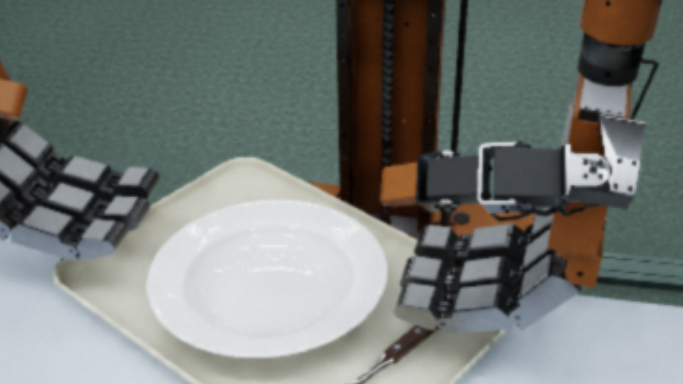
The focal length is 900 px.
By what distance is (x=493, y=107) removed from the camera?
236.5cm

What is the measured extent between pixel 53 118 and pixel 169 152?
0.355m

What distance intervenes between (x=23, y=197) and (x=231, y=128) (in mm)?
1467

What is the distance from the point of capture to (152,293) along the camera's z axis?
0.793 metres

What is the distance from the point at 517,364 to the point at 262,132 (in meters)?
1.579

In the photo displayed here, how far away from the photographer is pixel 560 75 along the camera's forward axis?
8.202ft

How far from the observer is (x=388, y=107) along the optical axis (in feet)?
4.090

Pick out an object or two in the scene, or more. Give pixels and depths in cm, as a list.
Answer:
- fork (405, 343): 77.2 cm
- white rimmed bowl (274, 293): 82.8 cm

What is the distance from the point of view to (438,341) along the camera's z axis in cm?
78.9

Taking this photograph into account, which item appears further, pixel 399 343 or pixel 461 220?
pixel 461 220

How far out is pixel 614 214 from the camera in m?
1.989

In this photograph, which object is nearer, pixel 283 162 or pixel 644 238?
pixel 644 238

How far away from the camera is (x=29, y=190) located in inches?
33.38

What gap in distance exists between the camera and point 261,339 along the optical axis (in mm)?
751

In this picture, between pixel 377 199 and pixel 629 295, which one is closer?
pixel 377 199

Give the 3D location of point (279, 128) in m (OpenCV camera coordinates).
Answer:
(-0.156, -0.162, 2.295)

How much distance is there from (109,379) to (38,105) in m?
1.774

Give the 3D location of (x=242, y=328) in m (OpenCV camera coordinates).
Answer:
(-0.086, 0.119, 0.794)
